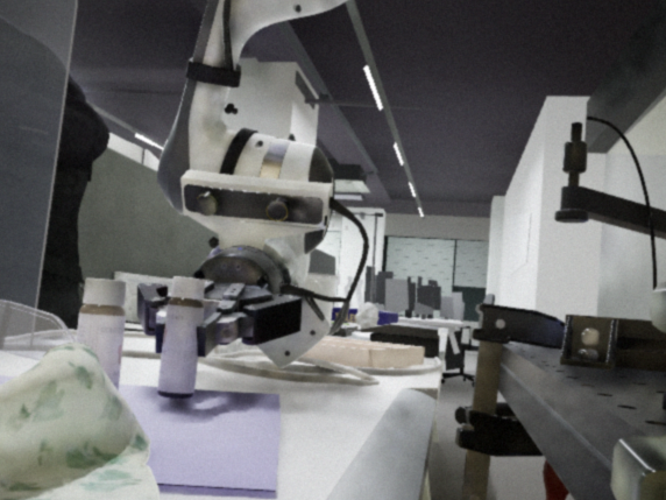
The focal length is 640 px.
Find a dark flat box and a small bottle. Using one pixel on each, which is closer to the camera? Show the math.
Dark flat box: at (383, 329), depth ≈ 113.7 cm
Small bottle: at (174, 353), depth ≈ 40.9 cm
Depths: 40.9 < 113.7
Closer to the camera: small bottle
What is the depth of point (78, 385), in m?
0.26
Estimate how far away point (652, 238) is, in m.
0.70
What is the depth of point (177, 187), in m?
0.64
